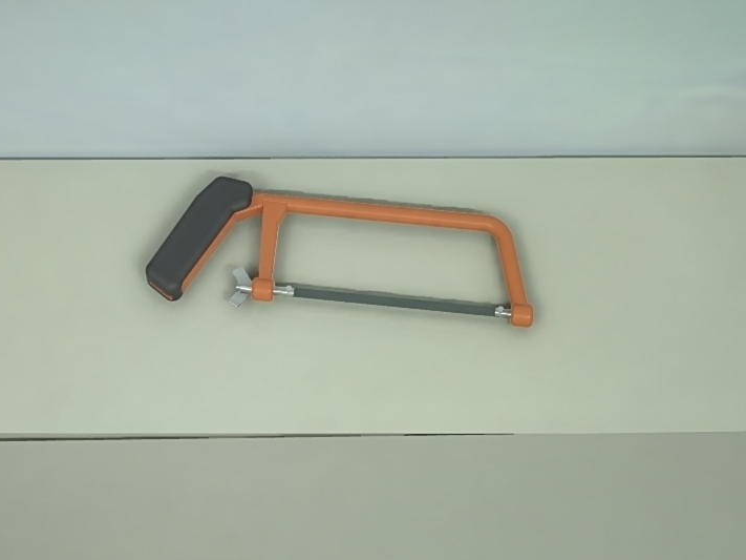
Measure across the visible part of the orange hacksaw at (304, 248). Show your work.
Real size ≈ 22.9 cm
Opposite edges: (168, 235), (520, 269)
Apparent size = √((520 − 168)² + (269 − 235)²) = 354 px
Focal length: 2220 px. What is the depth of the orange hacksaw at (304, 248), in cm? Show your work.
Depth = focal length × real size ÷ apparent size = 2220 × 22.9 ÷ 354 = 143.6 cm
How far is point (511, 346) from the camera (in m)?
1.426
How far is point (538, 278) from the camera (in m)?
1.445
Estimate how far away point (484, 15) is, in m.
1.336
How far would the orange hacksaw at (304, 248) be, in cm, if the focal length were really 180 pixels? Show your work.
Depth = focal length × real size ÷ apparent size = 180 × 22.9 ÷ 354 = 11.6 cm
